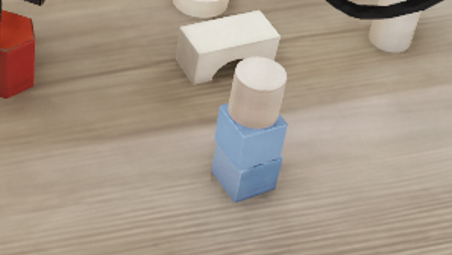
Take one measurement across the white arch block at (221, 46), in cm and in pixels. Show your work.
True size ≈ 7.0 cm
Edge pixels: (175, 58), (277, 33)
Size in pixels = √((277 − 175)² + (58 − 33)²) = 105 px
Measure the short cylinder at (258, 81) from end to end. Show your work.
True size ≈ 4.0 cm
Edge pixels: (249, 127), (264, 57)
Size in pixels = √((264 − 249)² + (127 − 57)²) = 72 px
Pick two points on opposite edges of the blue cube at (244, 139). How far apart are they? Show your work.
True size ≈ 4.0 cm
Edge pixels: (215, 133), (283, 147)
Size in pixels = √((283 − 215)² + (147 − 133)²) = 69 px
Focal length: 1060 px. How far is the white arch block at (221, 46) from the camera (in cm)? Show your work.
Depth = focal length × true size / size in pixels = 1060 × 7.0 / 105 = 70.7 cm
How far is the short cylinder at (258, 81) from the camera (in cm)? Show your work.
Depth = focal length × true size / size in pixels = 1060 × 4.0 / 72 = 58.9 cm
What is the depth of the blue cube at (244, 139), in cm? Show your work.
Depth = focal length × true size / size in pixels = 1060 × 4.0 / 69 = 61.4 cm
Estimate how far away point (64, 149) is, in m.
0.65
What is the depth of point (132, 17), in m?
0.75
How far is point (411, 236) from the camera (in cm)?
61.8
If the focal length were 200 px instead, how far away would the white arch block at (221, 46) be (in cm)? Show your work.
Depth = focal length × true size / size in pixels = 200 × 7.0 / 105 = 13.3 cm
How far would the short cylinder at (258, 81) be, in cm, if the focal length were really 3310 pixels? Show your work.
Depth = focal length × true size / size in pixels = 3310 × 4.0 / 72 = 183.9 cm
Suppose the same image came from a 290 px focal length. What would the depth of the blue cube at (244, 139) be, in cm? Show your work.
Depth = focal length × true size / size in pixels = 290 × 4.0 / 69 = 16.8 cm
